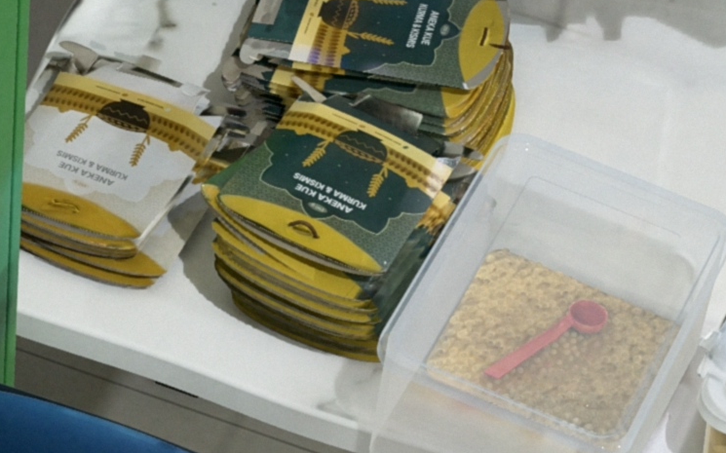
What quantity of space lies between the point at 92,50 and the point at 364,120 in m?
0.287

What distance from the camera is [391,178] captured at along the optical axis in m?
2.910

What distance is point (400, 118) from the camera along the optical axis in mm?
2978

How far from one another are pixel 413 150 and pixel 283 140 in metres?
0.117

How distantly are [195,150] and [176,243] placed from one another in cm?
9.9

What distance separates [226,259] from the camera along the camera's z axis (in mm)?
2847

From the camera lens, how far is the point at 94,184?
2955 mm

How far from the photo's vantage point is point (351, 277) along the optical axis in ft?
9.308

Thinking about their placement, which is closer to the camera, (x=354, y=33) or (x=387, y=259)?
(x=387, y=259)

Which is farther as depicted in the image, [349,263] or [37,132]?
[37,132]

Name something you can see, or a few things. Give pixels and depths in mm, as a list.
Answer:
- clear plastic container [552, 264]: 2807 mm
- green yellow packaging box [347, 206]: 2869 mm

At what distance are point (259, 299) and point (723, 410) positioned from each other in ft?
1.330

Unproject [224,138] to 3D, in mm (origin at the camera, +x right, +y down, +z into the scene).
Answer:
(-125, -79, 3063)

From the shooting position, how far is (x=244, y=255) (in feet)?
9.298

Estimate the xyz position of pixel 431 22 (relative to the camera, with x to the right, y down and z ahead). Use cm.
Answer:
(6.2, -18.5, 308.5)

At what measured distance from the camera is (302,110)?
295.7 centimetres

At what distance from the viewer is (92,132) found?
3.002m
